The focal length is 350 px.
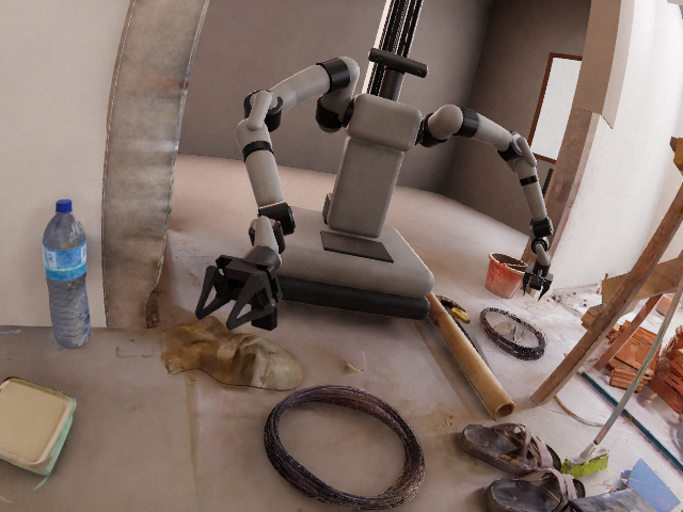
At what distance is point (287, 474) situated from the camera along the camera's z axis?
0.487 m

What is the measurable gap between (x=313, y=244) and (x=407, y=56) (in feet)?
2.162

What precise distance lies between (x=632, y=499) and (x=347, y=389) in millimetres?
637

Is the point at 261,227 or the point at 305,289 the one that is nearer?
the point at 261,227

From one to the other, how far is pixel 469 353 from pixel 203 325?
2.267 ft

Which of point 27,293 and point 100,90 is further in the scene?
point 27,293

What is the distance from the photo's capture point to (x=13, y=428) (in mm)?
322

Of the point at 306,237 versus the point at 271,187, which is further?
the point at 306,237

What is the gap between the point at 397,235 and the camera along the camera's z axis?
4.136ft

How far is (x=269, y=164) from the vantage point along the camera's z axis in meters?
0.667

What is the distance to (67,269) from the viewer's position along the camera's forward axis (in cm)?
52.1

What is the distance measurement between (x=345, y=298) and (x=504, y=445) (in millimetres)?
549

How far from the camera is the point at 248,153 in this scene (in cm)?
67.3

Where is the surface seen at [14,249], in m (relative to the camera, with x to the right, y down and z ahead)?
(-0.670, -0.014, 0.507)

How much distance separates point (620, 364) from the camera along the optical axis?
1.042 m

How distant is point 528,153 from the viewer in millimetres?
964

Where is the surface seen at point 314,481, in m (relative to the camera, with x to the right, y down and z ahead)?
(-0.041, 0.342, 0.461)

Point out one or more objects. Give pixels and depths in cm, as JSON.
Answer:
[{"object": "crumpled brown cloth", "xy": [273, 366], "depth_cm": 68.4}, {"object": "brown sandal", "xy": [506, 458], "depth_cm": 57.8}, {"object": "bamboo stick", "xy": [478, 374], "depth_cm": 82.5}, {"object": "cream lid", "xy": [20, 422], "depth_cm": 33.8}, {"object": "clear water bottle", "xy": [78, 331], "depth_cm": 57.7}, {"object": "long green strip", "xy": [633, 418], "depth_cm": 77.2}]
